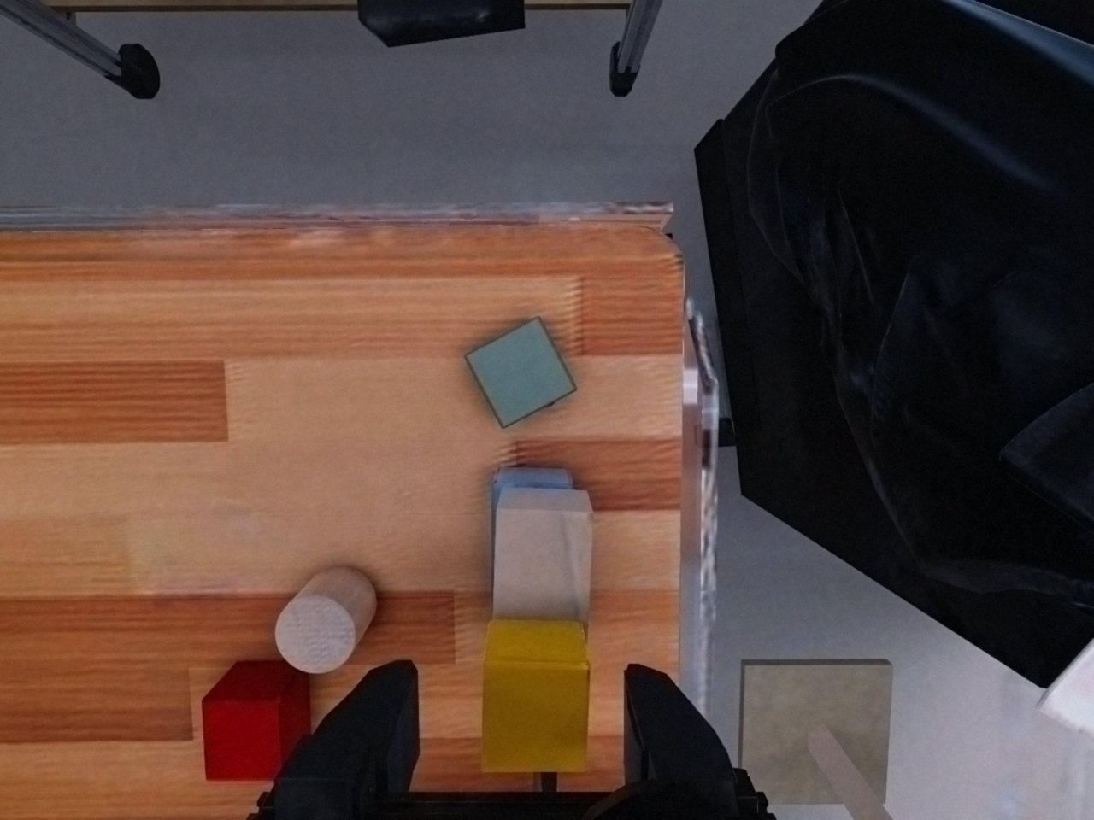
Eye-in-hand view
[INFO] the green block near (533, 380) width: 29 mm.
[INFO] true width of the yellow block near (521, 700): 28 mm.
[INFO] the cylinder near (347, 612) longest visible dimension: 40 mm.
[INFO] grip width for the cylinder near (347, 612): 27 mm.
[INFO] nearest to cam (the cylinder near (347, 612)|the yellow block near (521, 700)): The yellow block.
